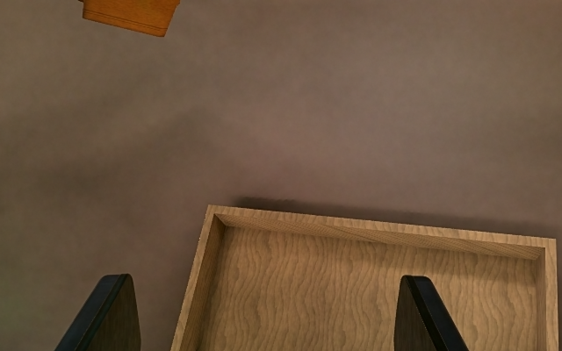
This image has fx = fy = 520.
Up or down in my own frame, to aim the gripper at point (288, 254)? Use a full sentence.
For pointing at point (288, 254), the required vertical shift in the end effector's frame is down.
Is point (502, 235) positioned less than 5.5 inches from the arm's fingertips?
no
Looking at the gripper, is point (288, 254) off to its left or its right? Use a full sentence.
Compared with the jaws, point (288, 254) is off to the right.
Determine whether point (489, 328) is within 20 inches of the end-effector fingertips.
yes
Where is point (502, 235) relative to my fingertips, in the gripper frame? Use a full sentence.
The TCP reaches point (502, 235) after a tool-frame translation of 7.2 inches to the right, 4.3 inches down and 10.7 inches forward.
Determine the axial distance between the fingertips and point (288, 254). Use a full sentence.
To be level with point (288, 254), the gripper must still advance 13.0 inches.
